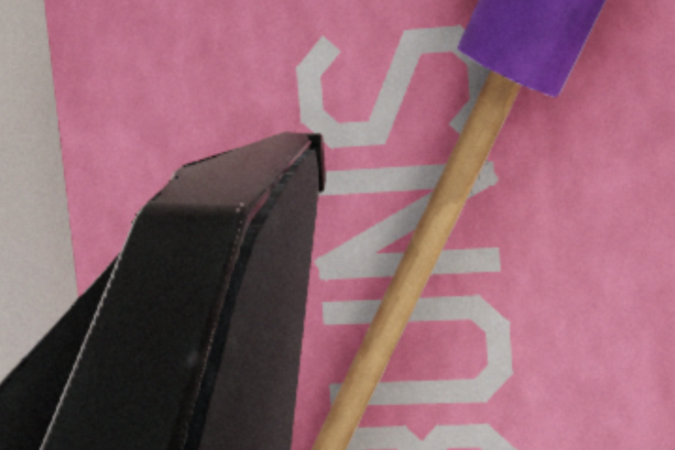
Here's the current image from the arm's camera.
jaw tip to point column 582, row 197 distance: 0.039 m
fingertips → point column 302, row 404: 0.063 m
